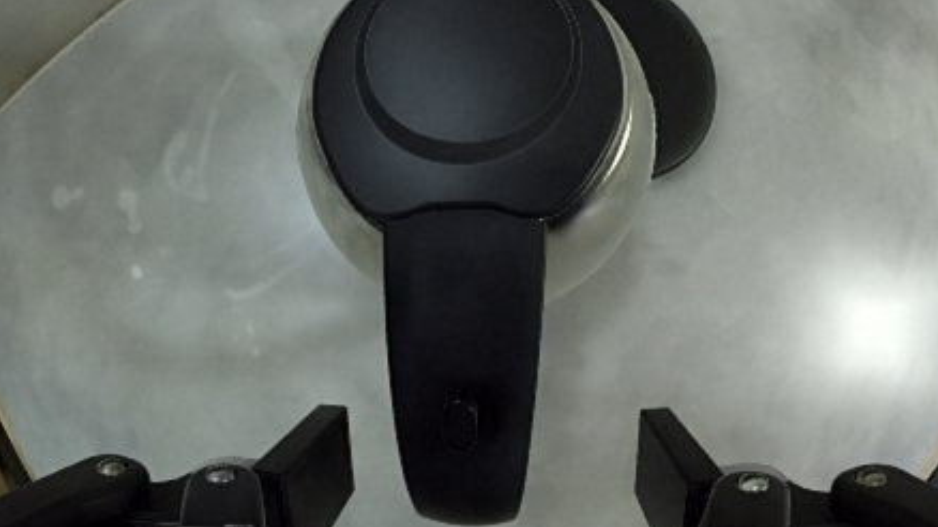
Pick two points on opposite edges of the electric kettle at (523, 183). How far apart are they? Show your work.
Real span ≈ 10.5 cm
Opposite edges: (336, 246), (655, 139)
Span in pixels = sqrt((655 - 336)^2 + (246 - 139)^2) = 336 px
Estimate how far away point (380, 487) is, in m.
0.306
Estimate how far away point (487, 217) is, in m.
0.123
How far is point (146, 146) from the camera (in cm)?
30.6
